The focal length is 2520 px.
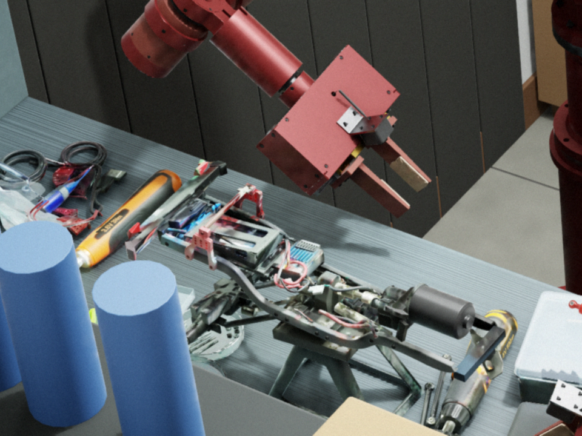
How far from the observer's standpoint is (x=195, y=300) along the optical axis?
8.256 feet

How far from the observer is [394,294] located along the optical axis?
2.261 metres

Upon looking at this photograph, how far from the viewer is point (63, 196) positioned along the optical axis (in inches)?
104.41

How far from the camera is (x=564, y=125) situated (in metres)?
2.697

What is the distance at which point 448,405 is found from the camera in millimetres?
2320

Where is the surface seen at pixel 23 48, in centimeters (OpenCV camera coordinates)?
(-29.8, -19.0, 281.0)

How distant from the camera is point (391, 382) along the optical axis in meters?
2.391

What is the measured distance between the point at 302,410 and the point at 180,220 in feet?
1.677

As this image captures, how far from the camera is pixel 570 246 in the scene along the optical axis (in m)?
2.763

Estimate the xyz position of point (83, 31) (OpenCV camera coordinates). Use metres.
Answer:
(-0.238, -0.214, 2.891)

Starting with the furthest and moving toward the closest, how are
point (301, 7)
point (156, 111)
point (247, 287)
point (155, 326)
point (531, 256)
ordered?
1. point (531, 256)
2. point (301, 7)
3. point (156, 111)
4. point (247, 287)
5. point (155, 326)

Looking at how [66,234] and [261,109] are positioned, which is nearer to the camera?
[66,234]

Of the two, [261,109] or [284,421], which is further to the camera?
[261,109]

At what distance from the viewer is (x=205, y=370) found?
1.914m

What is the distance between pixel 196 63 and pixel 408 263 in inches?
26.11

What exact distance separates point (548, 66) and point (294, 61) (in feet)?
4.529

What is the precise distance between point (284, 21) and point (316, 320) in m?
0.990
